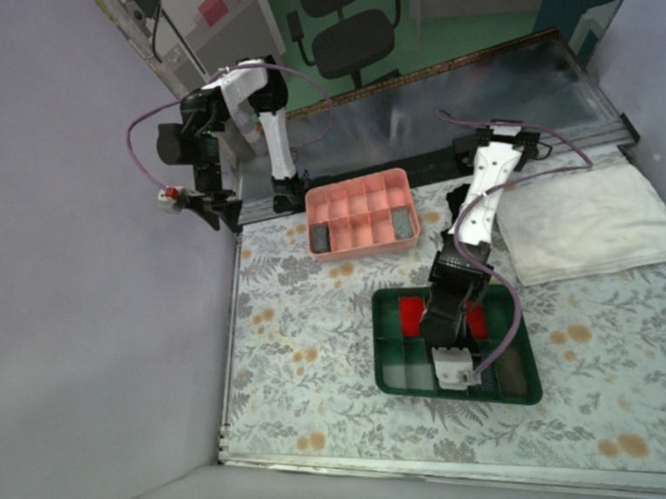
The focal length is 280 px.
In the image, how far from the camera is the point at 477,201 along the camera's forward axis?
48.4 cm

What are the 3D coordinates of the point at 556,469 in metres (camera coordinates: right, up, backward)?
(0.429, -0.434, -0.617)

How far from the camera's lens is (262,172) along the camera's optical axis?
111.5cm

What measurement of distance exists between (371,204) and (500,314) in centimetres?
45.5

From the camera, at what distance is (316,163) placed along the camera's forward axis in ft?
3.50

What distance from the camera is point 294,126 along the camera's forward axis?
3.861 ft

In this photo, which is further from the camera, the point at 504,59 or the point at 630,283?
the point at 504,59

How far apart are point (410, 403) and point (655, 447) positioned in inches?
16.36

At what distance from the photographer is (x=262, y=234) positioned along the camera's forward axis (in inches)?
38.92

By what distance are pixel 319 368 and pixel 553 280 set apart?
608mm

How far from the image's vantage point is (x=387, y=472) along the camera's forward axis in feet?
2.17

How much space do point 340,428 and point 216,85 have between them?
0.83 metres

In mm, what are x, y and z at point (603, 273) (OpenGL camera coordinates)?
(597, -55, -722)

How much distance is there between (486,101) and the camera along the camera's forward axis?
996 millimetres

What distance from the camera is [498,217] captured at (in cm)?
81.4

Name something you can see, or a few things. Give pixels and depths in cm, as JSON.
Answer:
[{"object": "white folded cloth", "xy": [563, 227], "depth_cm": 76.4}, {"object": "grey rolled socks", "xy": [396, 216], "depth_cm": 82.6}, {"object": "pink divided box", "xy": [363, 210], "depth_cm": 92.8}]

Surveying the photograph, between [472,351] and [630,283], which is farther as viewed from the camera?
[630,283]

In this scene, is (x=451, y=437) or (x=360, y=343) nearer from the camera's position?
(x=451, y=437)
